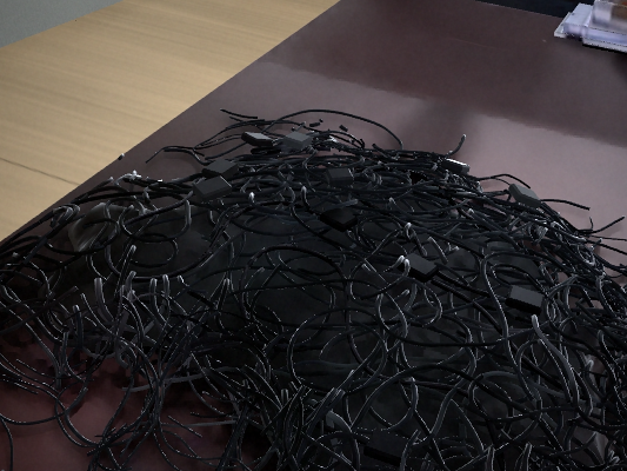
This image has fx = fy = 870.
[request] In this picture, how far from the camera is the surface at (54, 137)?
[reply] Looks like 1902 millimeters.
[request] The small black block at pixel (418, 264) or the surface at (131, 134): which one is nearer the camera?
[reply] The small black block at pixel (418, 264) sits closer.
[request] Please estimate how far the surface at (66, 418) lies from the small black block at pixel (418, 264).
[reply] 94 millimeters
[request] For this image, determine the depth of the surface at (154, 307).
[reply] 214 millimeters from the camera.
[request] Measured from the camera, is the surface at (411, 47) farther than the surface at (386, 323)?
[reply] yes
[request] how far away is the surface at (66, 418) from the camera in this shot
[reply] The depth is 200 millimeters.
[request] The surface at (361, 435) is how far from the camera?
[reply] Roughly 184 millimeters from the viewpoint.
